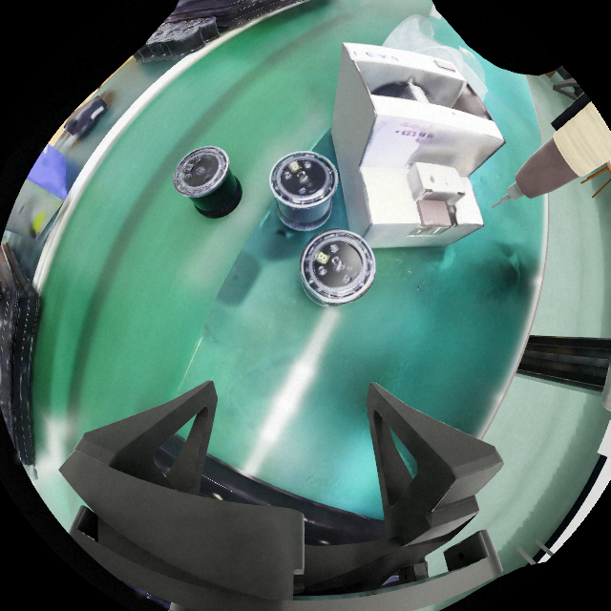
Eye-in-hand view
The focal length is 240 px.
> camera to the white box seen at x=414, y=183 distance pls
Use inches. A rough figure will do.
Around 8 in.
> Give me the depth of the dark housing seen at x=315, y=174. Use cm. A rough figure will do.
Around 23 cm.
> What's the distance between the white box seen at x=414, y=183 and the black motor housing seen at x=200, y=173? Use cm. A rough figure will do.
Around 23 cm.
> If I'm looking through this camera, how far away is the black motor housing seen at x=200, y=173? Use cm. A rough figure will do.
Around 23 cm.
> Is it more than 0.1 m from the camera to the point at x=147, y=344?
Yes.
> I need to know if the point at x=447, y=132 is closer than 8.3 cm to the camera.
No.
